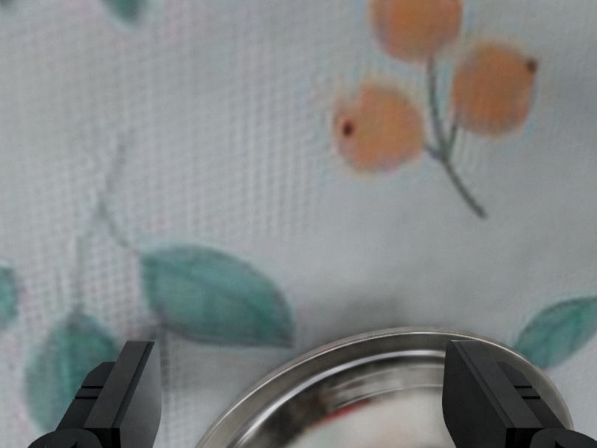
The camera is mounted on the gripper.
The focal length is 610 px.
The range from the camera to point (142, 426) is 13cm.
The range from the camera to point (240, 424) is 17cm.
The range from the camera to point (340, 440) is 16cm.
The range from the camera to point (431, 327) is 17cm.
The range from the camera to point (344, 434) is 16cm.
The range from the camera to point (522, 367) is 18cm.
